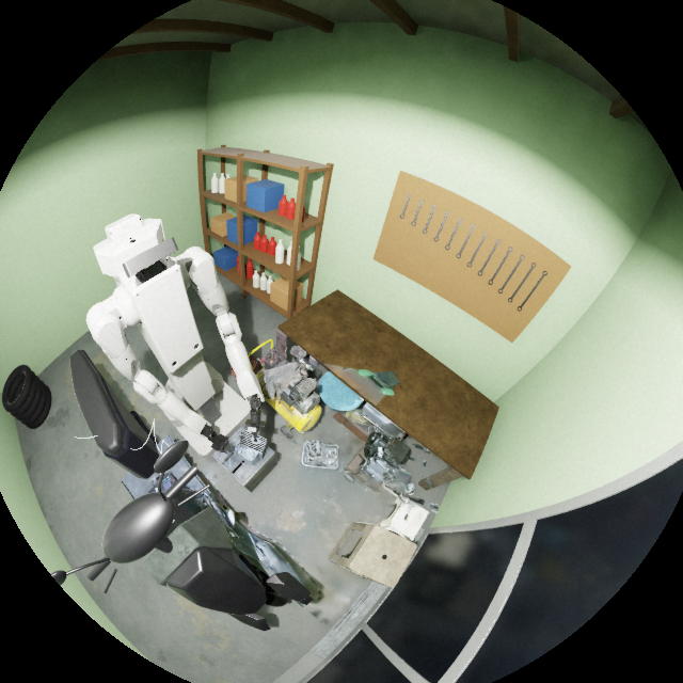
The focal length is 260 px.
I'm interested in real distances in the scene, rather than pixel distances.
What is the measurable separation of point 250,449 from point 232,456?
202mm

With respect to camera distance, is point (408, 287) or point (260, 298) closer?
point (408, 287)

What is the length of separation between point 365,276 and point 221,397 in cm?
142.7

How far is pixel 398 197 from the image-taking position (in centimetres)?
144.8

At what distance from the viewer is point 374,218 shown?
1657 millimetres

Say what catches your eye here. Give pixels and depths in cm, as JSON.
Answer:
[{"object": "brown woven stool", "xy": [359, 559], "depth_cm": 97.1}, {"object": "motorcycle engine", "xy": [394, 474], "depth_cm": 149.2}, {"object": "yellow air compressor tank", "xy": [299, 407], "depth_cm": 157.1}, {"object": "gray cloth rag", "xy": [283, 377], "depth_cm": 146.6}]

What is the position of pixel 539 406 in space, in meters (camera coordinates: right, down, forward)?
(1.209, 0.394, 1.210)

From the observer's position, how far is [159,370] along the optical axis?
189.0 centimetres

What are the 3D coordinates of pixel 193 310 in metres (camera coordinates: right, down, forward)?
(-1.574, -0.335, 2.414)

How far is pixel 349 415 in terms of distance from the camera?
6.232ft

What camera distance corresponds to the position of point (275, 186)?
1.743 metres

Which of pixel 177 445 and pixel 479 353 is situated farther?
pixel 479 353

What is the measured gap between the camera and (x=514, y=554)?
0.601m

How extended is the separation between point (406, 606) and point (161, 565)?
49.50 inches

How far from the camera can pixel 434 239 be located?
1.485 metres

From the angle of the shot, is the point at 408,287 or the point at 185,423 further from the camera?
the point at 408,287

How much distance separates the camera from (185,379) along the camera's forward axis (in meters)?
1.049

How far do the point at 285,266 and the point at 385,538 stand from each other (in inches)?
83.97
